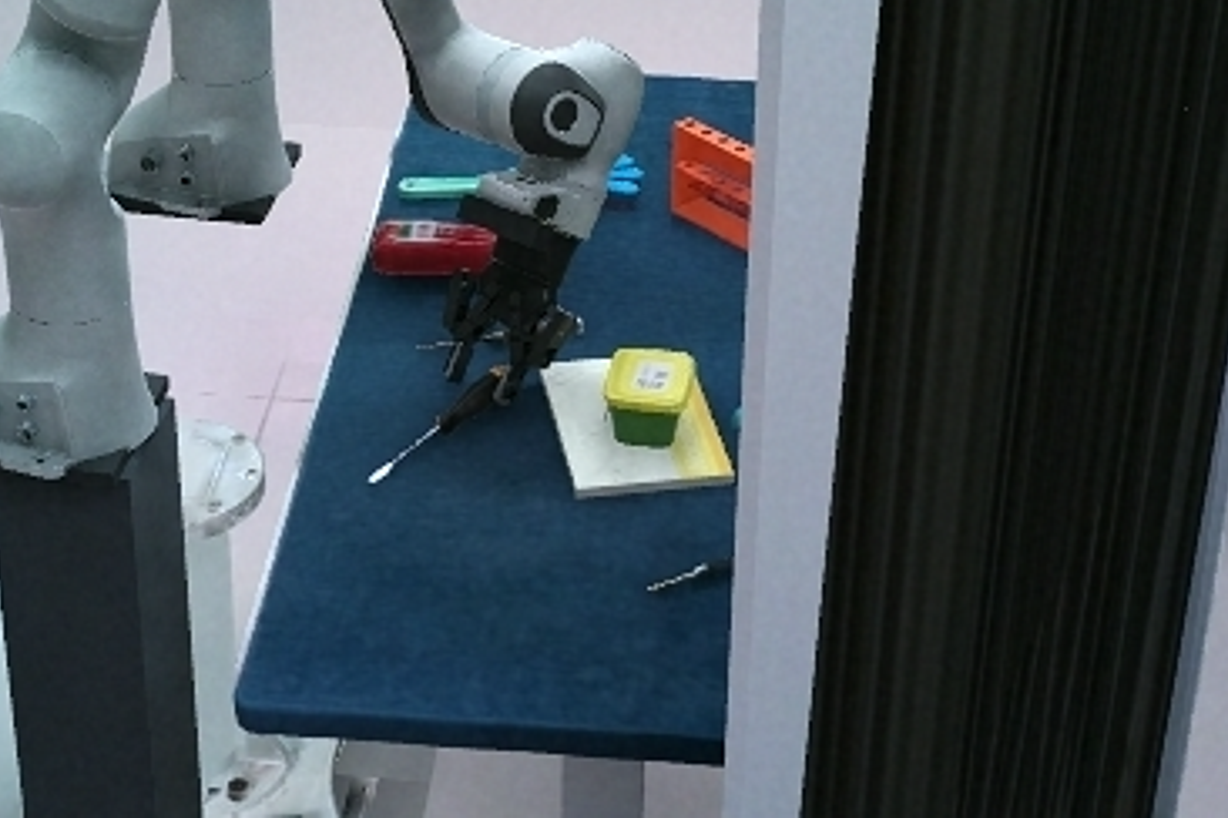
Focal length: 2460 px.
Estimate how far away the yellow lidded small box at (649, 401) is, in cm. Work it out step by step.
Physical span ≈ 9.8 cm
Opposite edges: (649, 348), (649, 448)
Span in pixels = 448 - 348 = 100 px
Distance = focal length * physical span / span in pixels = 2460 * 9.8 / 100 = 241.1 cm
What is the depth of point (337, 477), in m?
2.252
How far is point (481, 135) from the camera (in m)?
2.273
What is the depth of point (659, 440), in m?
2.268
